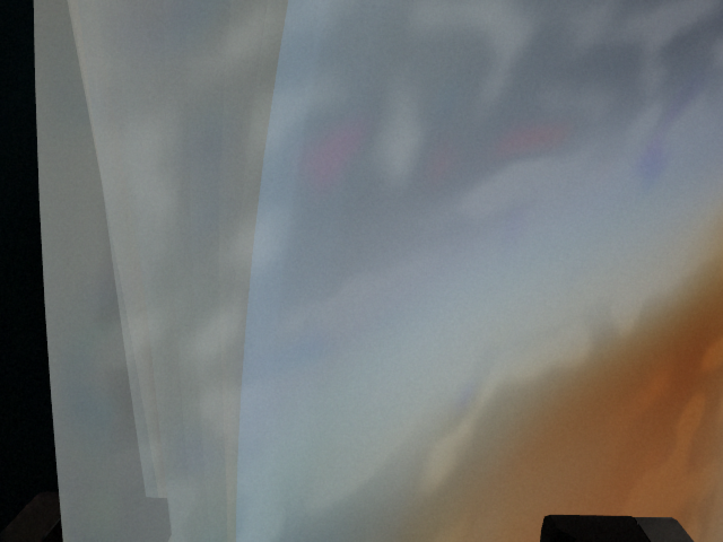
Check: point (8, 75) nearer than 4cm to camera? no
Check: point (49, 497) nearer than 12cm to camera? yes
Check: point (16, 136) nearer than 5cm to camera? no
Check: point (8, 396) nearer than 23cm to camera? yes
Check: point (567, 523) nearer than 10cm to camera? yes
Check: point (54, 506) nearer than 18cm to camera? yes
